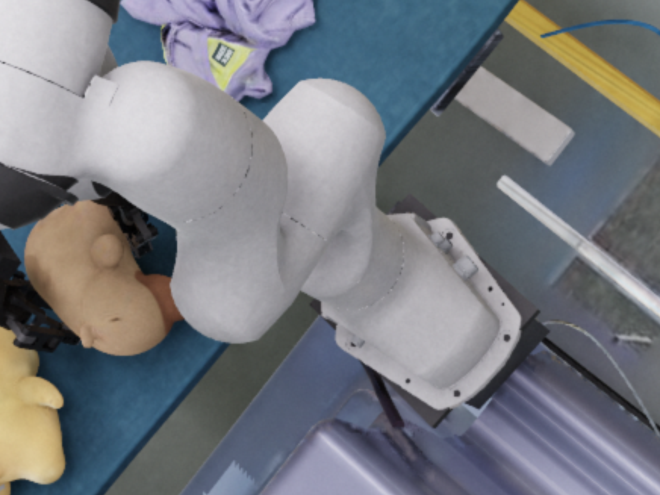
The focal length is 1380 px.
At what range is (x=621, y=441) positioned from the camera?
1753 mm

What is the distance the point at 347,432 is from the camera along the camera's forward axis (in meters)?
1.511

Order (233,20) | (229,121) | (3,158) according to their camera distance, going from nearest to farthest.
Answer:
1. (3,158)
2. (229,121)
3. (233,20)

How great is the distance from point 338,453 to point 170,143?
623mm

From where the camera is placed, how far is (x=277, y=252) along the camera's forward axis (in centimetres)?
115.2

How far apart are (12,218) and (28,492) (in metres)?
0.783

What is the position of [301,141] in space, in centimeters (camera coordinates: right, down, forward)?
(-2.4, -9.1, 118.6)

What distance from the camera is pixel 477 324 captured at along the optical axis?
1436 millimetres

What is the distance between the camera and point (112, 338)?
1541 mm

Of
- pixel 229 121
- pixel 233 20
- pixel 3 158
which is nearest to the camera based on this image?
pixel 3 158

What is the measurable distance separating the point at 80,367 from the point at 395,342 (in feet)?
1.446

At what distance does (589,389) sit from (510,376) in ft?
0.344

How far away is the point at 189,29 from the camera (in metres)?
1.681

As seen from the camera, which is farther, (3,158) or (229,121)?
(229,121)

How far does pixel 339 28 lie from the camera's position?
1.650 meters

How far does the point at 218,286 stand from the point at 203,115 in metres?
0.233

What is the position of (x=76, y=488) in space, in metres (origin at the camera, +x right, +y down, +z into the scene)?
(-0.296, 0.281, 1.636)

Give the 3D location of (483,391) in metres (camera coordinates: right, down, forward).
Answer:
(0.198, 0.185, 1.784)

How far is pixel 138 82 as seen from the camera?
0.966 m

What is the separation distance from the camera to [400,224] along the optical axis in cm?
144.1

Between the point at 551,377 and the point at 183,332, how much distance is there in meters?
0.501

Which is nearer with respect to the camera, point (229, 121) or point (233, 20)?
point (229, 121)
